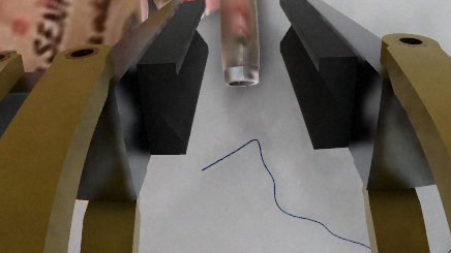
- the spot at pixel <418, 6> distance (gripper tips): 3.7 inches.
